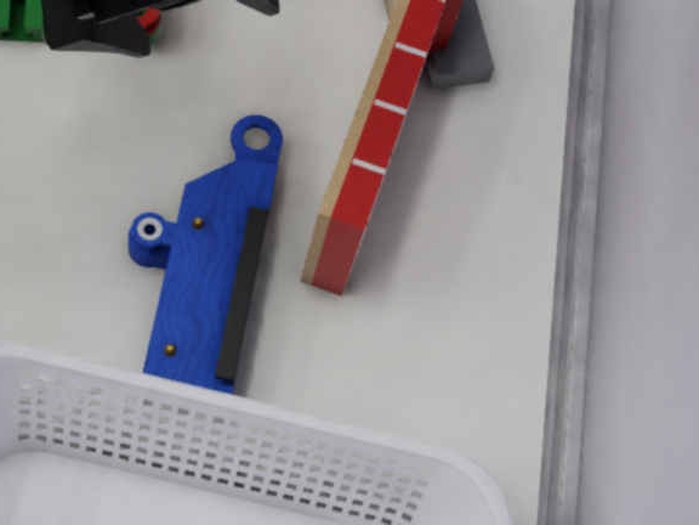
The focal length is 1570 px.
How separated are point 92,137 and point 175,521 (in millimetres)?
277

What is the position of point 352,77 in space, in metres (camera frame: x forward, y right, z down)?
(1.127, 0.002, -0.133)

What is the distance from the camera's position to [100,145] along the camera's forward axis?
107.9 cm

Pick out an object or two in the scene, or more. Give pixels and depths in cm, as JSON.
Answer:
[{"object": "white plastic basket", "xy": [126, 492], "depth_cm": 98.0}, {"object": "blue angular plate", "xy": [197, 315], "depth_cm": 100.5}]

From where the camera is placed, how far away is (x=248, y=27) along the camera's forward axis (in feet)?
3.713

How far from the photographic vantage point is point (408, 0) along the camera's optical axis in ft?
3.370

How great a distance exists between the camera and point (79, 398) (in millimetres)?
1007

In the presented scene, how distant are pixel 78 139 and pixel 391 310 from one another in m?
0.245

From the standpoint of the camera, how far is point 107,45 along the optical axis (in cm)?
89.9

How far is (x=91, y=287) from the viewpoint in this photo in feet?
3.404

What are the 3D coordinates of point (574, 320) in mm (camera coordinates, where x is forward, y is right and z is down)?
(1091, 156, 40)

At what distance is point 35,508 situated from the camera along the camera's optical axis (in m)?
0.969

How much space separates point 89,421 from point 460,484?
22.6 cm

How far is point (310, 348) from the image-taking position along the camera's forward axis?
3.416 feet

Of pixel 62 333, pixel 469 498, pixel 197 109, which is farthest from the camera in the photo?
pixel 197 109

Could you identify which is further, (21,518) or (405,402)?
(405,402)

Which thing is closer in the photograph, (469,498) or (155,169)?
(469,498)

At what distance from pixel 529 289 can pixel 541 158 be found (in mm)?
103
